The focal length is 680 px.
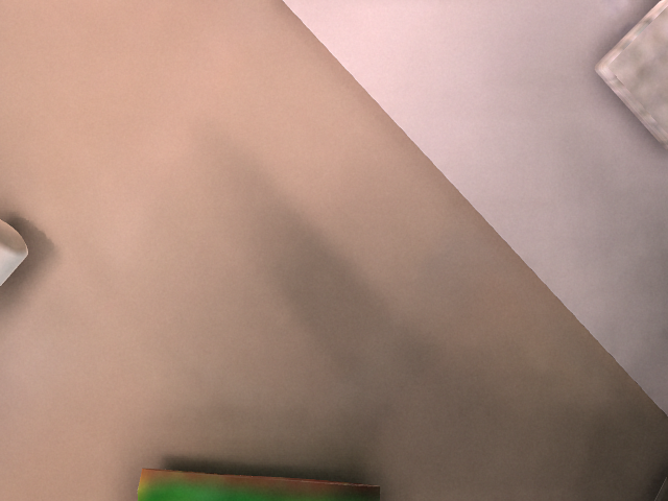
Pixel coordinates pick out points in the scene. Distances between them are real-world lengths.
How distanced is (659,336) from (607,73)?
59 millimetres

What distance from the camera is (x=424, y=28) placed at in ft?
0.448

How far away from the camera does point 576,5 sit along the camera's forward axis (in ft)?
0.450

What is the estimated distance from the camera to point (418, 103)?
5.49 inches

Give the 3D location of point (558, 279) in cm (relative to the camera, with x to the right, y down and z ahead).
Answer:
(4.9, 0.6, 14.8)

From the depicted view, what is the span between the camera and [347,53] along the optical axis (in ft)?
0.449

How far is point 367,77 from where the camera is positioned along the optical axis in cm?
13.8

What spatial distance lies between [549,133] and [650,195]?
0.026m

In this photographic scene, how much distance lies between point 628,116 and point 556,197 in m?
0.022

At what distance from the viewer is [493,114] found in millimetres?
140

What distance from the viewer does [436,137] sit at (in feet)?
0.462

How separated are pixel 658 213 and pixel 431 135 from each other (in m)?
0.052

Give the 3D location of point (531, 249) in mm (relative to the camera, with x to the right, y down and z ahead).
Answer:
(42, 0, 146)

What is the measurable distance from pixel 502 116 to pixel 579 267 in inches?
1.45

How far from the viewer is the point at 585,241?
14.6 centimetres

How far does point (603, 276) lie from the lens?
0.485 ft

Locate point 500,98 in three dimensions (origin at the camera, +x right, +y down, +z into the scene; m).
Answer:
(0.034, -0.031, 0.140)
